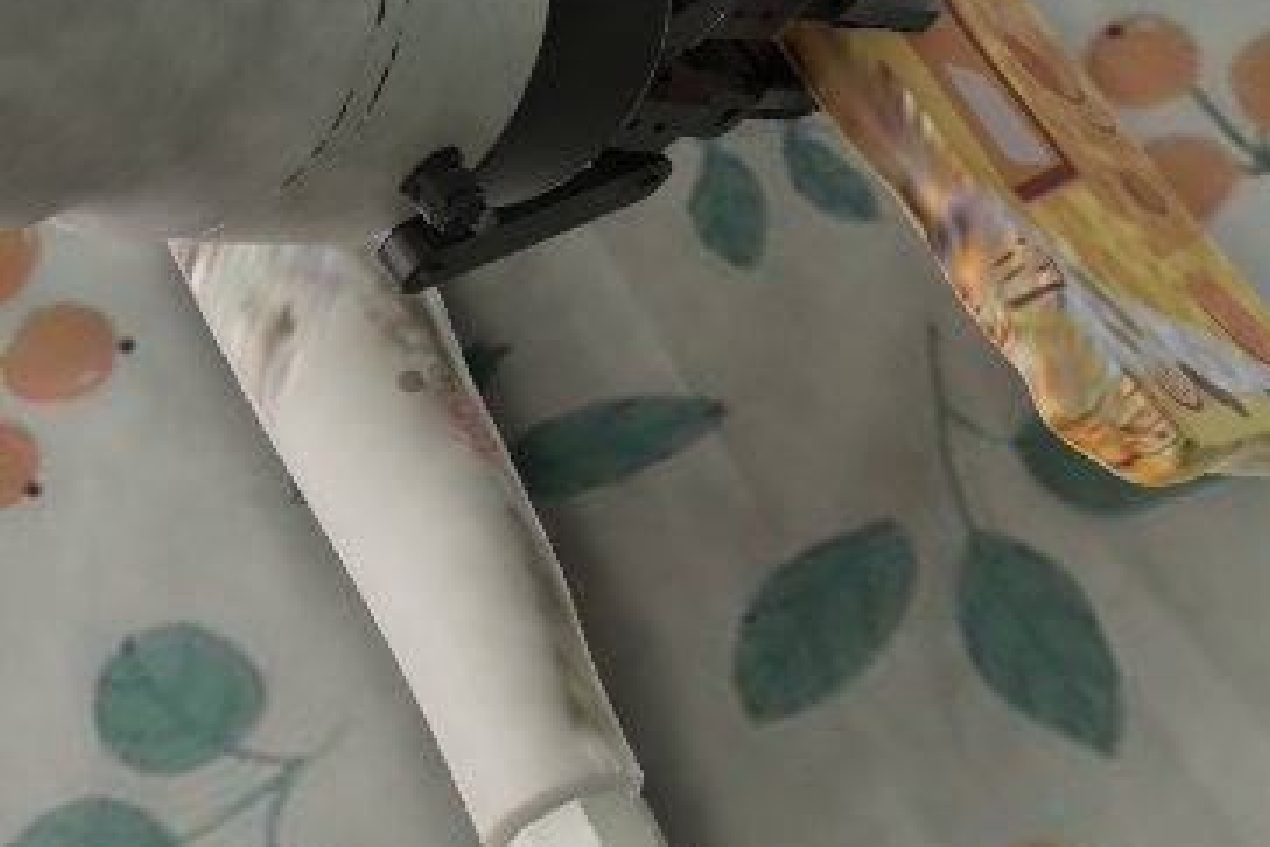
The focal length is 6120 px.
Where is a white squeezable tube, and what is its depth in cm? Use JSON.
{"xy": [411, 533], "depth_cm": 111.5}
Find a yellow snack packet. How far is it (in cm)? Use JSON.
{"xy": [1114, 302], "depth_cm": 108.8}
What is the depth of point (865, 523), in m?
1.15
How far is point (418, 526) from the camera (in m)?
1.11
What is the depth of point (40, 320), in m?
1.16
